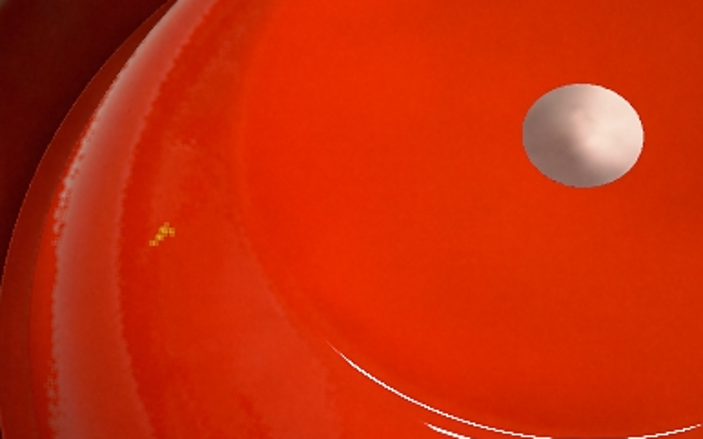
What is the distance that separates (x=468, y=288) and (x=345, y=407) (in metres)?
0.022

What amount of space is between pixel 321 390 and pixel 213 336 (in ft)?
0.060

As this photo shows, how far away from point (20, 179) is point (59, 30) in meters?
0.023

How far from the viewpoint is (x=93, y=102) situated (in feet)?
1.930

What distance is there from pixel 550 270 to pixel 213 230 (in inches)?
1.76

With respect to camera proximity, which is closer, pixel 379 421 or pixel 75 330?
pixel 379 421

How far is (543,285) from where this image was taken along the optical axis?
1.682 ft

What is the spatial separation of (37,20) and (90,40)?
0.015 metres

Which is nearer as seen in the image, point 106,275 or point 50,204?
point 106,275

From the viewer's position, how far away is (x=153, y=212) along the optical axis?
530mm

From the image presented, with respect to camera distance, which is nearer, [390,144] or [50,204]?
[390,144]

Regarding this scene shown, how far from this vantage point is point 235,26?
0.537 m

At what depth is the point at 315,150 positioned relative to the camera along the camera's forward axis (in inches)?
20.59

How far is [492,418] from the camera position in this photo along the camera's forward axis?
1.650 ft

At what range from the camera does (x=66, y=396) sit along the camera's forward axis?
0.546 m

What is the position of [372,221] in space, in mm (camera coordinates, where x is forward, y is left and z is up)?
(517, -3, 0)

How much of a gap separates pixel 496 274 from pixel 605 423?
0.084 ft

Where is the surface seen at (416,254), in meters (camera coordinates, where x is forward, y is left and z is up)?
(0.515, -0.008, -0.004)

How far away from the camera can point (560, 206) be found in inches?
20.41

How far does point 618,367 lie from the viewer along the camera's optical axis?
0.507 metres

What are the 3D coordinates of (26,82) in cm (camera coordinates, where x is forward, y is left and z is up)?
(57.9, 4.7, 2.0)
